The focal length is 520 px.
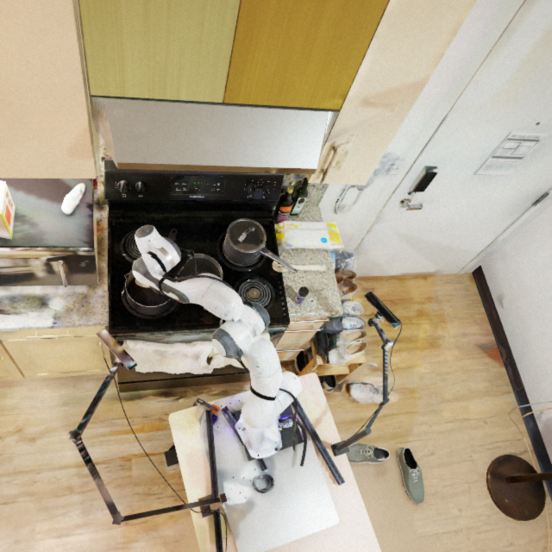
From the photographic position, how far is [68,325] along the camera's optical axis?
83.94 inches

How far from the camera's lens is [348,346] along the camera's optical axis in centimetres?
277.8

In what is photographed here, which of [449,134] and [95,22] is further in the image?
[449,134]

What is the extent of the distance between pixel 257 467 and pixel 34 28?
1.713 metres

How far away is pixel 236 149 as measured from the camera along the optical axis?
1.619 meters

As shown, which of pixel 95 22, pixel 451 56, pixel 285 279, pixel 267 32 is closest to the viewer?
pixel 95 22

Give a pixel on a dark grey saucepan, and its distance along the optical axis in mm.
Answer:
[236,257], 2315 mm

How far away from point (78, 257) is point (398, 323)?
1.273 metres

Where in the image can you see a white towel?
[196,360]

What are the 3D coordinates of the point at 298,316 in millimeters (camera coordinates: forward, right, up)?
(2389, 105, -184)

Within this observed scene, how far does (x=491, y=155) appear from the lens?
8.300ft

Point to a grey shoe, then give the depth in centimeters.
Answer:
(415, 480), 294.0 centimeters

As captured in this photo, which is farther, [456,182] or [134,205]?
[456,182]

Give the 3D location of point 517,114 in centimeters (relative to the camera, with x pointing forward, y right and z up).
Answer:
(228.5, 106.0, 70.9)

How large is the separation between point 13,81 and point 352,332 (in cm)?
200.4

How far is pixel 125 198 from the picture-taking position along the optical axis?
2224 millimetres

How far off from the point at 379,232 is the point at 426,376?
3.302ft

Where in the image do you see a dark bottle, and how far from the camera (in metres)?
[279,212], 2.511 metres

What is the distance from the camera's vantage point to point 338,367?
9.813 feet

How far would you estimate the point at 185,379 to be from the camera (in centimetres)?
280.8

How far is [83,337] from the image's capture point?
2311 mm
